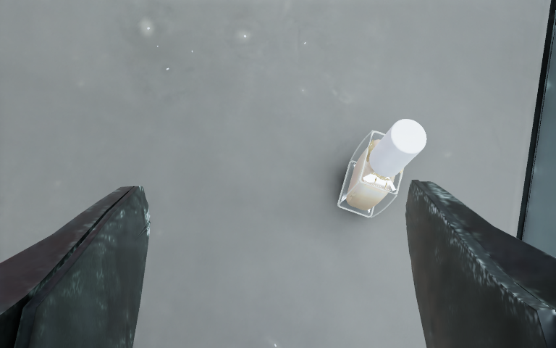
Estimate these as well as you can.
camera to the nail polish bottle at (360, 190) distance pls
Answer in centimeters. 28.0
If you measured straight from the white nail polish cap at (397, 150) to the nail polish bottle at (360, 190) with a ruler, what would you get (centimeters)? 3.5
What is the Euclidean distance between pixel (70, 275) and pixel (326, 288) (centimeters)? 20.8
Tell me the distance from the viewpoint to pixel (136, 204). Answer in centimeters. 14.1
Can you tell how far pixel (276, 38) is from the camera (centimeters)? 33.5
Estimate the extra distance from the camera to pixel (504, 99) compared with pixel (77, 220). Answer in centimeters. 22.8
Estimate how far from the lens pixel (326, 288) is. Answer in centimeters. 29.4
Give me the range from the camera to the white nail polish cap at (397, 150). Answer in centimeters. 25.1
